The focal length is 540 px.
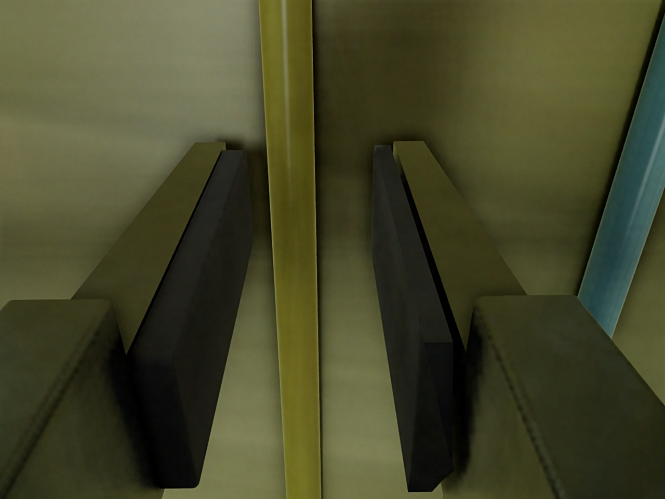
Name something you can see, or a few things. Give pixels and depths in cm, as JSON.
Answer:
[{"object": "yellow pencil", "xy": [289, 150], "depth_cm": 7.8}]

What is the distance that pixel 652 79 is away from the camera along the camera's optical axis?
3.02 inches

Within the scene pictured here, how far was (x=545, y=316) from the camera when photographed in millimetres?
33

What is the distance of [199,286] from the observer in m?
0.045

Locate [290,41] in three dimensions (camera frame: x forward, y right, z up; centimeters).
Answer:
(7.2, -0.6, 2.8)

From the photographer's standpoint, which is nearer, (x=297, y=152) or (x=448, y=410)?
(x=448, y=410)

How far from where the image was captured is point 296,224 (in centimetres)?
8.3

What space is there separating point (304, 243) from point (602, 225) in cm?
4.8

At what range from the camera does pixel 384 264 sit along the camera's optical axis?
6.1 centimetres

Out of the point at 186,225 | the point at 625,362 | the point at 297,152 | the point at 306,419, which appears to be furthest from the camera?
the point at 306,419

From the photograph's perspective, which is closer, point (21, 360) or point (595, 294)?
point (21, 360)

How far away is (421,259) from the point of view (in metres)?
0.047

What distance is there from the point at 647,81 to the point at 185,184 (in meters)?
0.066

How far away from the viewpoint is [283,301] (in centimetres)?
8.9

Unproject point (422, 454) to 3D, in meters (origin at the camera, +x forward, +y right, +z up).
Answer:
(0.041, 0.007, -0.016)

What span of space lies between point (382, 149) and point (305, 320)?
3.4cm

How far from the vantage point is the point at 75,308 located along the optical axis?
33 millimetres

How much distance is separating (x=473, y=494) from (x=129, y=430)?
2.3cm
